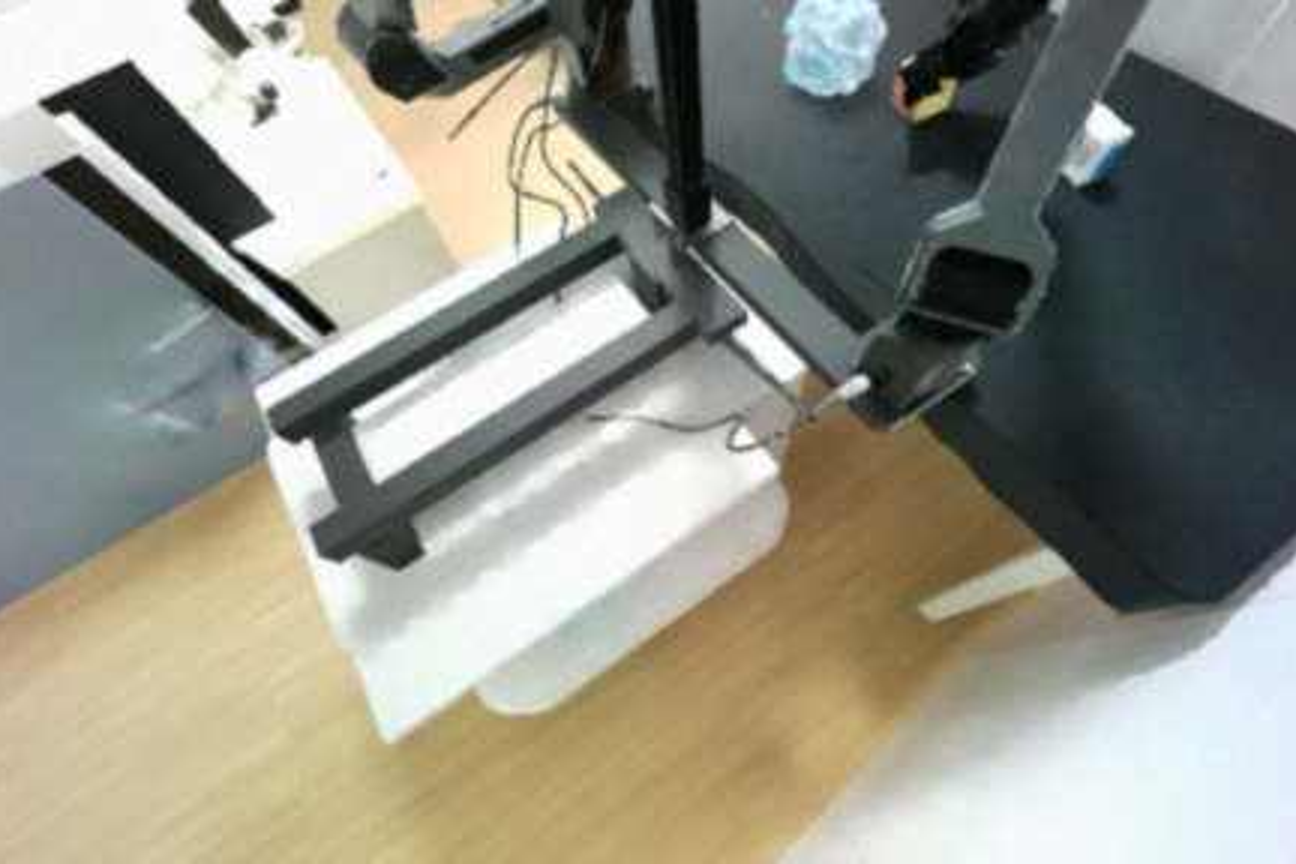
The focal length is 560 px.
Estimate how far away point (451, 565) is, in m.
0.701
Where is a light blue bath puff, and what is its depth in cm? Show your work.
Pixel: (817, 64)
Opposite edges: (786, 48), (879, 48)
Apparent size = 879 - 786 = 93 px
Physical size: about 12.5 cm
Distance from the camera = focal length * physical size / apparent size = 560 * 12.5 / 93 = 75.3 cm
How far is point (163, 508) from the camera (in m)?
1.495
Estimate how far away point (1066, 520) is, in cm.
56.7
